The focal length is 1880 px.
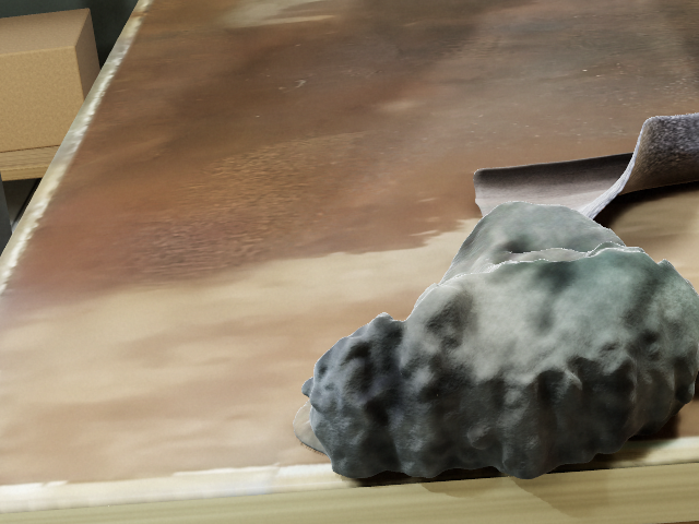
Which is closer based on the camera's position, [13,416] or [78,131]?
[13,416]

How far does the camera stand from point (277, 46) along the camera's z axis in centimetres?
109.6

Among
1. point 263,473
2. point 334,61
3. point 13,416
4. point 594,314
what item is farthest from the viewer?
point 334,61

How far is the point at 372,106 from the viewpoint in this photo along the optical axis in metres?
0.971

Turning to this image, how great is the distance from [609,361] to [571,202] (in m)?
0.236

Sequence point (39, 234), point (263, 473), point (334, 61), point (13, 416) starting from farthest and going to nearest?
point (334, 61), point (39, 234), point (13, 416), point (263, 473)

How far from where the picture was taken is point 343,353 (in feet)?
1.914

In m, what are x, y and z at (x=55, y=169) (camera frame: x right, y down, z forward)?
(-0.146, -0.046, 0.934)

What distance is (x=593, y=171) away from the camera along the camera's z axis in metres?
0.827

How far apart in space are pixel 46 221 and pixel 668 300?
0.361 metres

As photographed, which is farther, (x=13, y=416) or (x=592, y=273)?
(x=13, y=416)

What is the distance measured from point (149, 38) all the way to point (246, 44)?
0.233 feet

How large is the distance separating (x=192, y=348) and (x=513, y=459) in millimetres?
173

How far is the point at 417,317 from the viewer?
0.578 m

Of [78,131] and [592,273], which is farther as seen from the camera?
[78,131]

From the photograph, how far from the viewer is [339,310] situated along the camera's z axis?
73.7 centimetres

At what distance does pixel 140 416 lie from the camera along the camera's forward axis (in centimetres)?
67.1

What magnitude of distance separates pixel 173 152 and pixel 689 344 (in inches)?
15.72

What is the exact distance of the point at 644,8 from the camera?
3.558ft

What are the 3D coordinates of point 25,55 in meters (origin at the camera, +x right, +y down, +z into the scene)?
(-0.472, -0.302, 2.749)

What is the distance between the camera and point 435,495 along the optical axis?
2.013 ft

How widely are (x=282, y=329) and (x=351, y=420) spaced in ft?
0.464

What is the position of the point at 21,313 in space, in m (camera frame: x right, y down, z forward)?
(-0.134, 0.021, 0.770)
